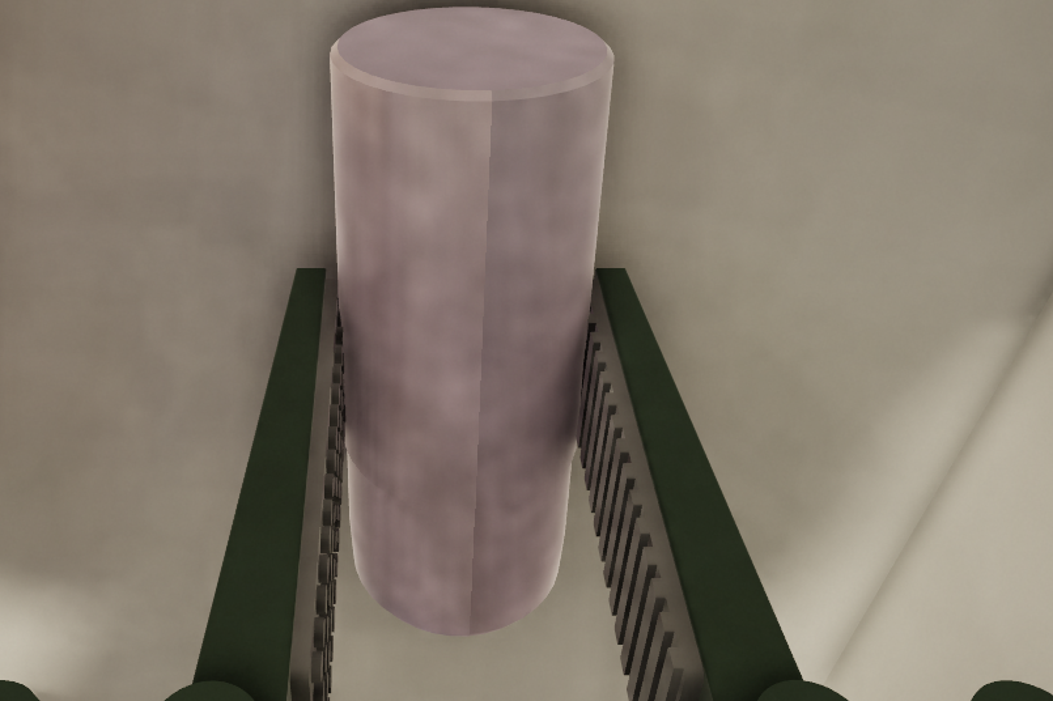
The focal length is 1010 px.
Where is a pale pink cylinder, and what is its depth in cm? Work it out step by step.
Location: (449, 538)
Edge pixels: (471, 6), (471, 635)
Size in the image = 635 - 6 = 629 px
Actual size ~ 9.8 cm
Depth = focal length * actual size / size in the image = 1010 * 9.8 / 629 = 15.7 cm
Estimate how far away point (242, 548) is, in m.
0.114
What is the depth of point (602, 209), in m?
0.175
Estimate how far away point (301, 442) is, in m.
0.128
